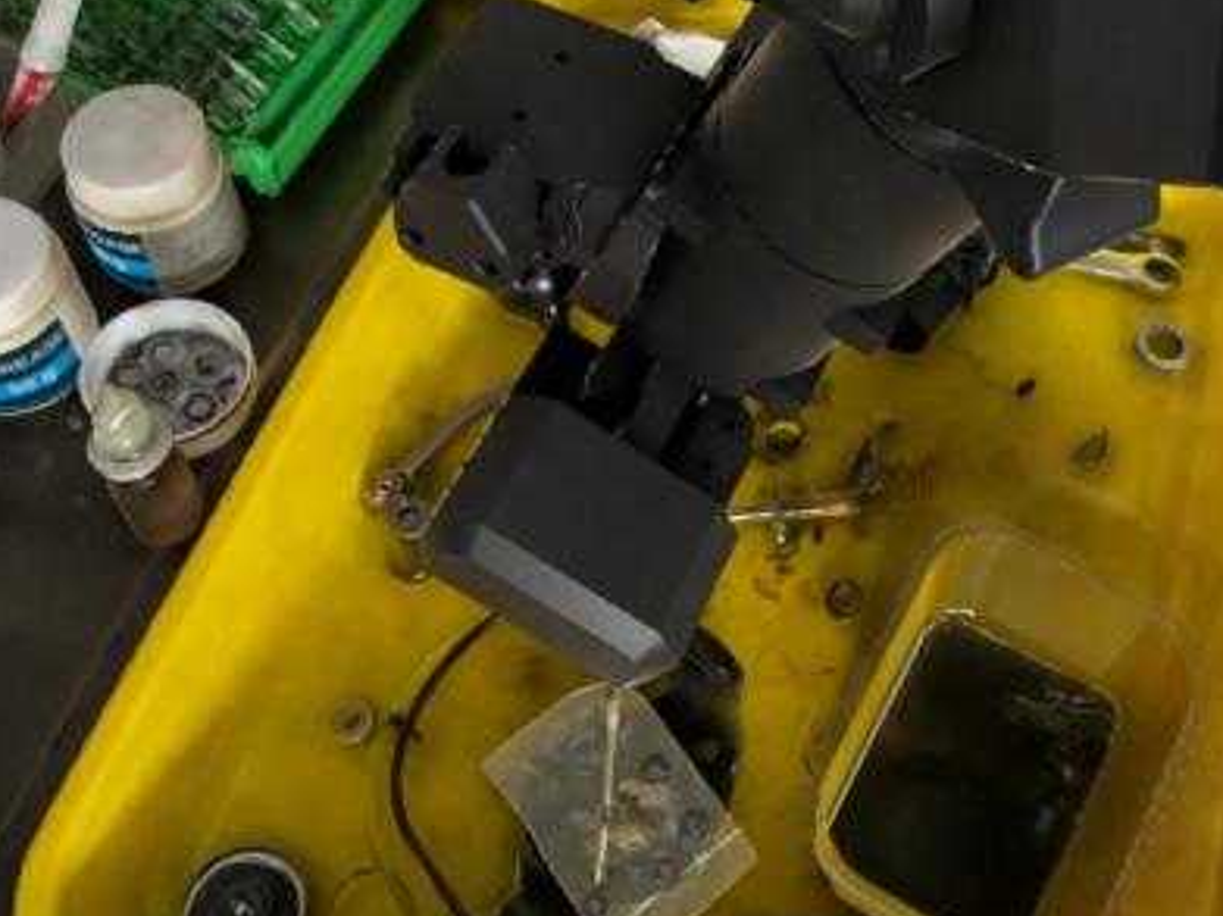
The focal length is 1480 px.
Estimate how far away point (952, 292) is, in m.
0.47
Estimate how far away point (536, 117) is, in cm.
33.0
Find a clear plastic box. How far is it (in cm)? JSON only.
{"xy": [939, 754], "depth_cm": 41.1}
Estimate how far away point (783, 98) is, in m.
0.28
